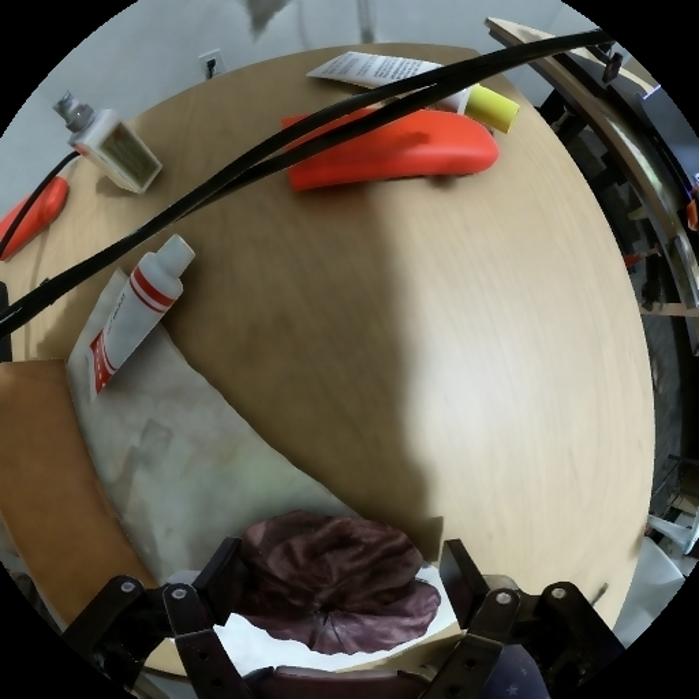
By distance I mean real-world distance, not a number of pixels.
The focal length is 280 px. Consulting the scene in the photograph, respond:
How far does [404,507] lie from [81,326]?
19.5cm

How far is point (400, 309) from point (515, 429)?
7.7cm

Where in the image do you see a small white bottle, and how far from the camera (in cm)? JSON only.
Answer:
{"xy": [129, 161], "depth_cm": 9.0}

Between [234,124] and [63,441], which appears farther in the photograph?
[234,124]

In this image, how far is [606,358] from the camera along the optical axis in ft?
0.376

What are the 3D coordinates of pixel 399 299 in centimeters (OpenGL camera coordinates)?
(2.0, 2.0, -11.3)

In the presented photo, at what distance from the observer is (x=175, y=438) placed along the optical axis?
4.13 inches

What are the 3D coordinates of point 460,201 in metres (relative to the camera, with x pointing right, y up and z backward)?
(0.054, 0.072, -0.117)

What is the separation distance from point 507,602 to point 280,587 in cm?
8.8

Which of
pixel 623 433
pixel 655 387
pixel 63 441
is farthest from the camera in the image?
pixel 655 387

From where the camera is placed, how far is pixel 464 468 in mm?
109

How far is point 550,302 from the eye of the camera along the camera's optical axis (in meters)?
0.115

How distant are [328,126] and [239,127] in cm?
6.5

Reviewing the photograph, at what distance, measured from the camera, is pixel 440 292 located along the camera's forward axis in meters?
0.114

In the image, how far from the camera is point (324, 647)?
8.4cm

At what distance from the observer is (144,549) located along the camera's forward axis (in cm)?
9.9

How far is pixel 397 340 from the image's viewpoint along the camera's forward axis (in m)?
0.112

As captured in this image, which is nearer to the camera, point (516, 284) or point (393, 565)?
point (393, 565)

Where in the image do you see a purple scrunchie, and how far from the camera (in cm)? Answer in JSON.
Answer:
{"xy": [296, 552], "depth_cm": 9.0}
